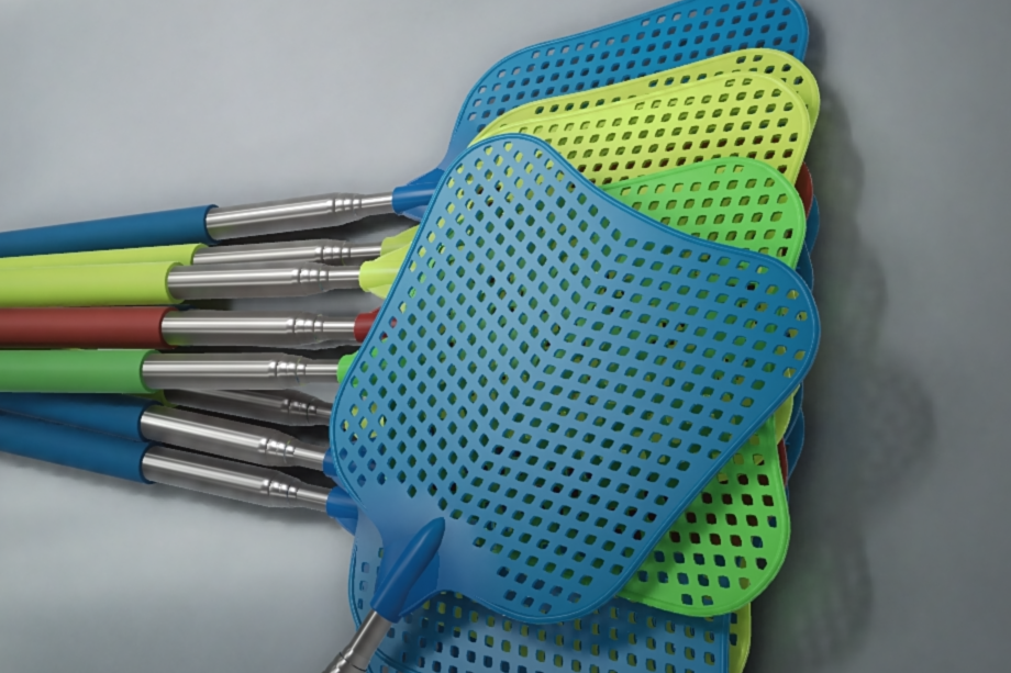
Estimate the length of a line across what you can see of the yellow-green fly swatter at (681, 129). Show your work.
Actual size ≈ 8.4 cm
Edges: (496, 129), (810, 129)
Size in the image = 810 - 496 = 314 px
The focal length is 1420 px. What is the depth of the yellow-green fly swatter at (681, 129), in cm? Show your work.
Distance = focal length × actual size / size in the image = 1420 × 8.4 / 314 = 38.0 cm
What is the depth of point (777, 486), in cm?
30.1
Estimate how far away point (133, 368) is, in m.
0.39
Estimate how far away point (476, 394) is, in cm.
34.7
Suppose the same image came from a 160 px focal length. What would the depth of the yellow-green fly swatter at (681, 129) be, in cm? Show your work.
Distance = focal length × actual size / size in the image = 160 × 8.4 / 314 = 4.3 cm
